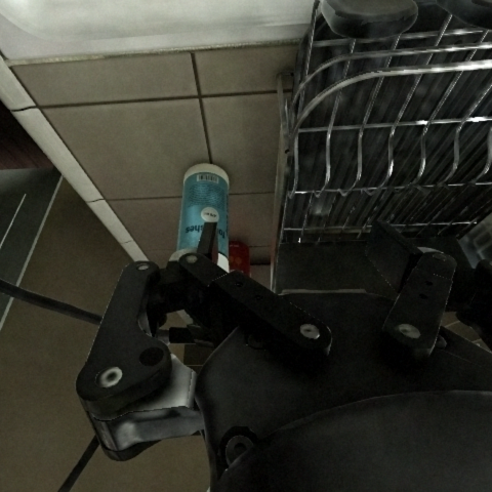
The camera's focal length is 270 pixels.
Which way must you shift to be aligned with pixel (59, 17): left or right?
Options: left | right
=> left
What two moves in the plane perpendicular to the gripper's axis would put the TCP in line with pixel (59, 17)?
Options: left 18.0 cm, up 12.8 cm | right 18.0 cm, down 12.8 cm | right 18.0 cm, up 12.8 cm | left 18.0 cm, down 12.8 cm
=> left 18.0 cm, up 12.8 cm
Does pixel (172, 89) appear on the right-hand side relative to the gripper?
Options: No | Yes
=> No
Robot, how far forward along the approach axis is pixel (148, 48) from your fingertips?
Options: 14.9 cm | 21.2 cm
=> 14.9 cm
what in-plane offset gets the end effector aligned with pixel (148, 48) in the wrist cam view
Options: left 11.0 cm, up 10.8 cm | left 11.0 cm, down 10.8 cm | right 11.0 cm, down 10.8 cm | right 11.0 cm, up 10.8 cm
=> left 11.0 cm, up 10.8 cm
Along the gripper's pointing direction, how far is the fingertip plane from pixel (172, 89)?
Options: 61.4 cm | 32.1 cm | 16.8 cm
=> 16.8 cm
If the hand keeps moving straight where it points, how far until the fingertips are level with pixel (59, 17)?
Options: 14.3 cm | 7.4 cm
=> 14.3 cm
